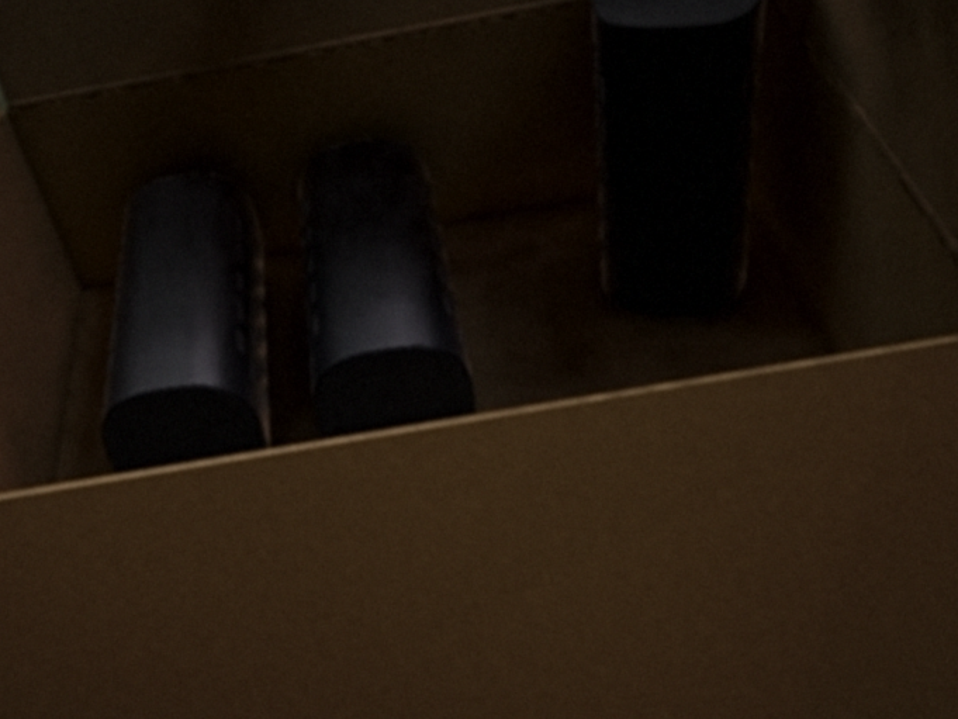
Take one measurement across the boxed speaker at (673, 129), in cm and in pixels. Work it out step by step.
True span ≈ 8.6 cm
Edge pixels: (596, 129), (755, 129)
Span in pixels = 755 − 596 = 159 px
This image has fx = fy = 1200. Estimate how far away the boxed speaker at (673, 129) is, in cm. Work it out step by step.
Depth = focal length × true span / span in pixels = 1200 × 8.6 / 159 = 64.9 cm
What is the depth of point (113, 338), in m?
0.703
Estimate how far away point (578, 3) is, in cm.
75.1
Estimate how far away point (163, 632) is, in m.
0.420
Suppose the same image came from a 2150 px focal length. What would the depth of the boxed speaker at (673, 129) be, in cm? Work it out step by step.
Depth = focal length × true span / span in pixels = 2150 × 8.6 / 159 = 116.3 cm
